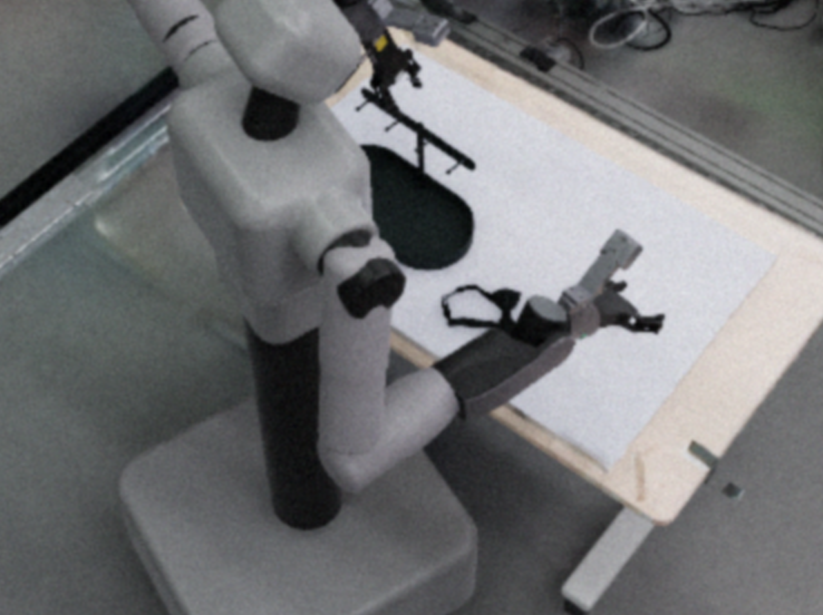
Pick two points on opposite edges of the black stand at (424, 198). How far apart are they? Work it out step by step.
Physical span ≈ 25.8 cm
Edges: (410, 116), (437, 269)
Span in the image = √((437 - 410)² + (269 - 116)²) = 155 px
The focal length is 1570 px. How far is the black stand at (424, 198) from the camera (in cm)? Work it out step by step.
Distance from the camera = focal length × physical span / span in the image = 1570 × 25.8 / 155 = 261.3 cm
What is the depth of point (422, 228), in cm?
266.5
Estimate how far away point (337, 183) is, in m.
1.973
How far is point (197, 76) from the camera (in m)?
2.132
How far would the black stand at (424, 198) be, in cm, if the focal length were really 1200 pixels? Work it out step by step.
Distance from the camera = focal length × physical span / span in the image = 1200 × 25.8 / 155 = 199.7 cm
